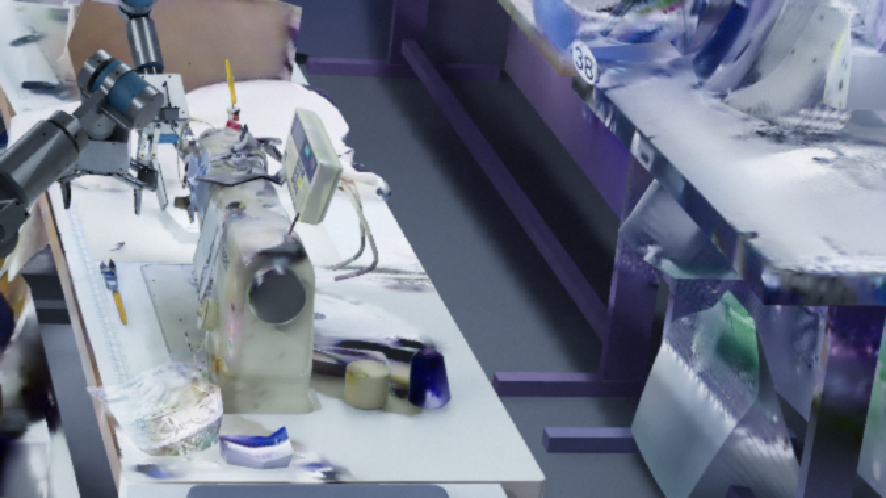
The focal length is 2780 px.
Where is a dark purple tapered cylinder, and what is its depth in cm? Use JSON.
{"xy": [427, 368], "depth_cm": 374.1}
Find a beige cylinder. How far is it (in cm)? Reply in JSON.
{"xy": [358, 384], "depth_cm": 371.9}
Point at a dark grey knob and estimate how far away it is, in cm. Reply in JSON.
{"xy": [271, 298], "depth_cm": 356.4}
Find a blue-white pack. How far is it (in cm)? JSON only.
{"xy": [255, 448], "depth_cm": 354.0}
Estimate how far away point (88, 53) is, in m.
4.75
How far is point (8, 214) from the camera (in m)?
3.42
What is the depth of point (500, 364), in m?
5.88
